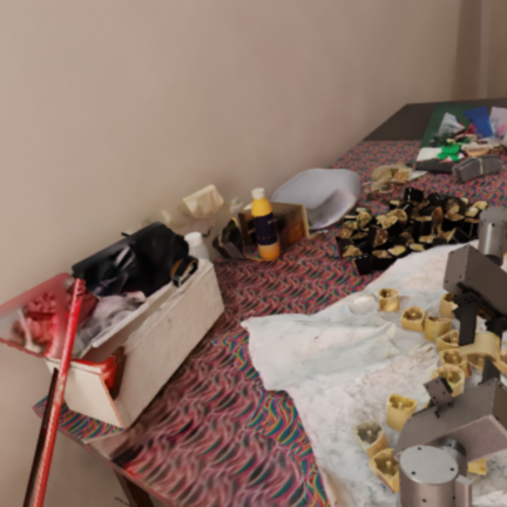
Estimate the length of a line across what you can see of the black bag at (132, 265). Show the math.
Real size ≈ 16.8 cm
Endpoints: (119, 240), (152, 302)
Size in the image = sqrt((152 - 119)^2 + (302 - 240)^2) = 70 px
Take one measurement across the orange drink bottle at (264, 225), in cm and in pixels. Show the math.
Real size ≈ 19.5 cm
Endpoints: (259, 198), (271, 258)
Size in the image = sqrt((271 - 259)^2 + (258 - 198)^2) = 61 px
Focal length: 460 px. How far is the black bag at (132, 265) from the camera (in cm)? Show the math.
Distance = focal length * real size / size in the image = 460 * 16.8 / 70 = 110.4 cm
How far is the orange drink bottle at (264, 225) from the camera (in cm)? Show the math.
Distance = focal length * real size / size in the image = 460 * 19.5 / 61 = 147.0 cm
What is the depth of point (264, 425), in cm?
89.5
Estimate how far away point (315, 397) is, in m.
0.876
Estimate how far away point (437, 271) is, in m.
1.147
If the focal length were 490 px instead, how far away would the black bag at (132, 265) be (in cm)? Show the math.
Distance = focal length * real size / size in the image = 490 * 16.8 / 70 = 117.6 cm
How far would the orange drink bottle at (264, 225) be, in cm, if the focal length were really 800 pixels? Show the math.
Distance = focal length * real size / size in the image = 800 * 19.5 / 61 = 255.7 cm
